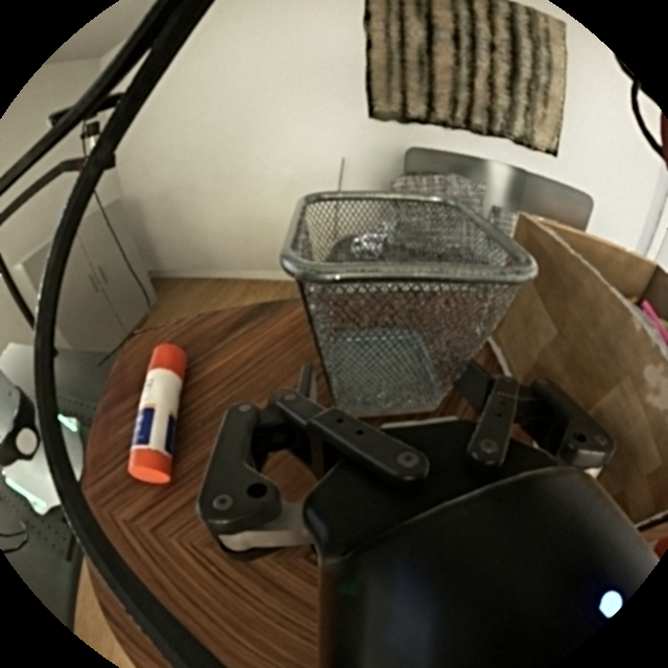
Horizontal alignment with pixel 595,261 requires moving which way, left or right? right
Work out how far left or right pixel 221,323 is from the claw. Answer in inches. 5.2 left
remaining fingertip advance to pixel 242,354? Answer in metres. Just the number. 0.039
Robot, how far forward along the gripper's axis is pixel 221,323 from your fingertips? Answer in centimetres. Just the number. 7.5
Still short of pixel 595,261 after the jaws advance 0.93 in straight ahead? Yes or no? no
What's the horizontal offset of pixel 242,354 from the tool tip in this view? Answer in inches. 4.0 left
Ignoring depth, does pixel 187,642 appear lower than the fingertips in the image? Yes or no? yes
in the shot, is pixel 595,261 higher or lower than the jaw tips higher
